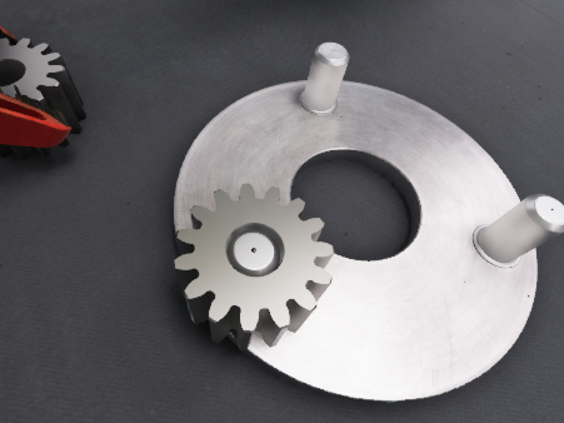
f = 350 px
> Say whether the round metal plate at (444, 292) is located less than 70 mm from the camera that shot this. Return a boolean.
False
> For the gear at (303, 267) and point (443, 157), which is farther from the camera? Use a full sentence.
As for the gear at (303, 267) and point (443, 157), the farther away is point (443, 157).
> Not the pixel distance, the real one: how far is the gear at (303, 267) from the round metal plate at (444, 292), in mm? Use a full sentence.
The direct distance between the gear at (303, 267) and the round metal plate at (444, 292) works out to 60 mm.
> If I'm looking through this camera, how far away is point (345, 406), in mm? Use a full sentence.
Point (345, 406) sits 108 mm from the camera.
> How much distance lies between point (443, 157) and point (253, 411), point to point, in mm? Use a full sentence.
The distance of point (443, 157) from point (253, 411) is about 124 mm.
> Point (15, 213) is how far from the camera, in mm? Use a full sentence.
From where the picture was taken, point (15, 213) is about 123 mm away.
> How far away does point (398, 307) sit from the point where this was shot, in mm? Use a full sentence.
The estimated depth of point (398, 307) from the camera is 118 mm.
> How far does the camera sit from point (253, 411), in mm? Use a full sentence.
The scene depth at point (253, 411) is 103 mm.
